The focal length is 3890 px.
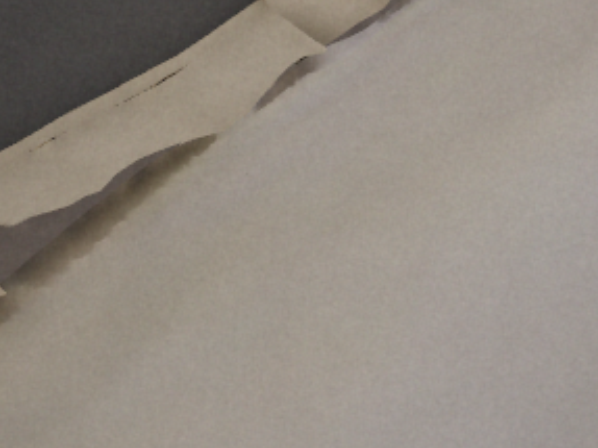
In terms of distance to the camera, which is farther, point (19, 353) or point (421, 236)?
point (19, 353)

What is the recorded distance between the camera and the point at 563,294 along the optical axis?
1.056 metres

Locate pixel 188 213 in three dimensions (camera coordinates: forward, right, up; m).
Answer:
(1.169, -0.033, 0.003)

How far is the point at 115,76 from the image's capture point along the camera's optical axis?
1.237m

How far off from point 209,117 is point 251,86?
0.69 inches

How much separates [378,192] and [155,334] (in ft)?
0.251

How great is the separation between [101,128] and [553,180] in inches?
7.67

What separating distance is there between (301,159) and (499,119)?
0.076m

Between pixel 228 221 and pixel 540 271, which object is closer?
pixel 540 271

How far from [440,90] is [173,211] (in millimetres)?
95

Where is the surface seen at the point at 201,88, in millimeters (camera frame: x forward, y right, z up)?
(1233, -31, 43)

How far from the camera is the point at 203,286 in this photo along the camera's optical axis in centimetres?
112.3

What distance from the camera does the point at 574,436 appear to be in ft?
3.413

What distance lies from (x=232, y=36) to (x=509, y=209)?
0.199m

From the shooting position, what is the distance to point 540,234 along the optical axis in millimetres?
1066

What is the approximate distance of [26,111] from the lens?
1.219 metres

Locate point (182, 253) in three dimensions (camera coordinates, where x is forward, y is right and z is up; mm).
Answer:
(1148, -34, -9)

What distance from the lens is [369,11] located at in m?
1.264

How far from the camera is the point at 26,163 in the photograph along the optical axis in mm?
1207

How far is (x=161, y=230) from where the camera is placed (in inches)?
46.09
